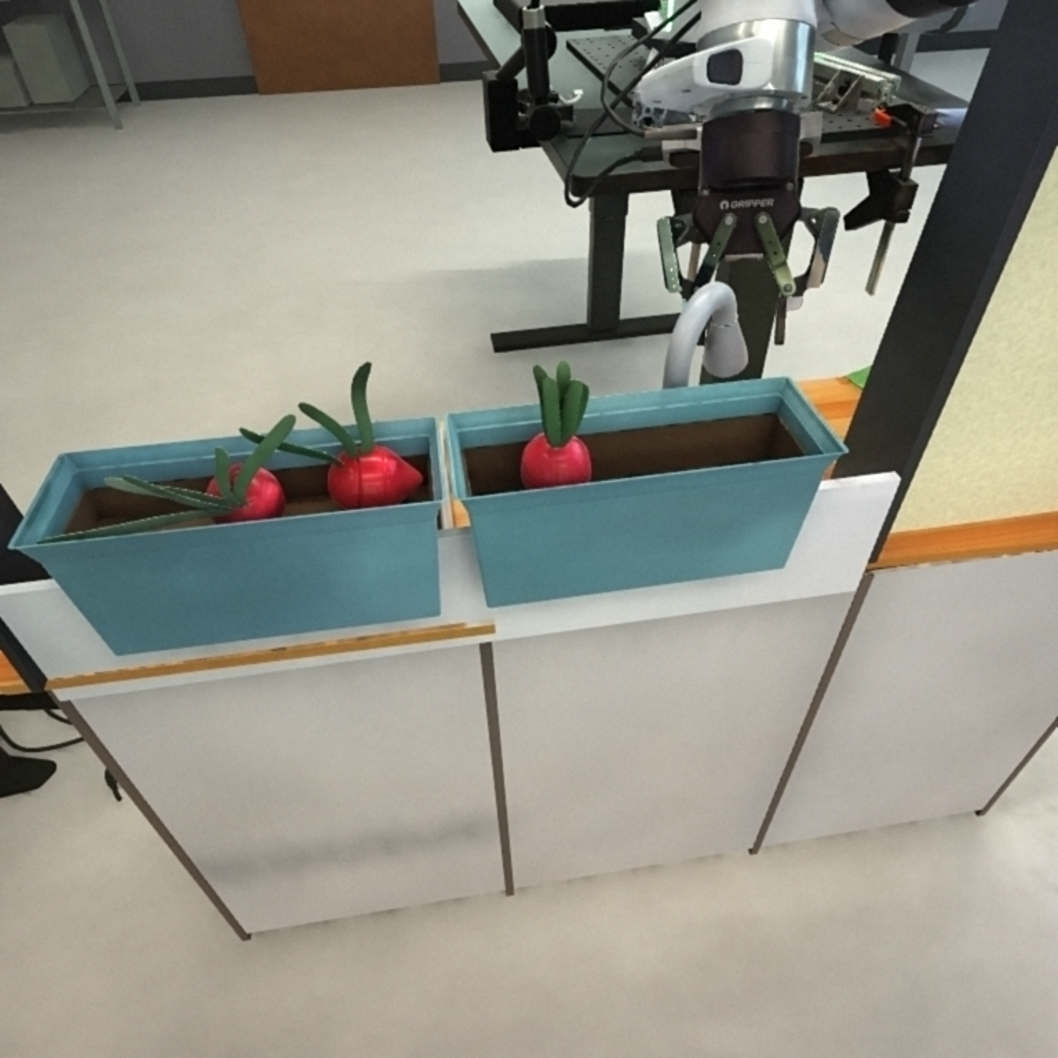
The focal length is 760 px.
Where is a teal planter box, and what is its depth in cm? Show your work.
Position in the image: (719, 471)
Edge pixels: (467, 511), (831, 465)
Span in the image = √((831 − 467)² + (511 − 465)²) = 367 px
Actual span ≈ 24.5 cm
Distance from the camera = focal length × actual span / span in the image = 760 × 24.5 / 367 = 50.7 cm
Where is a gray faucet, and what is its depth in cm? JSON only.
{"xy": [683, 343], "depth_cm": 56.1}
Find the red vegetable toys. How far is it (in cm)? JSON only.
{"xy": [389, 485], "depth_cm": 51.3}
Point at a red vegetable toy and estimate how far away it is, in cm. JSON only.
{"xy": [540, 466], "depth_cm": 51.0}
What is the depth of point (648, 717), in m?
0.77
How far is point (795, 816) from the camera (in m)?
0.98
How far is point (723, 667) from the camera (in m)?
0.73
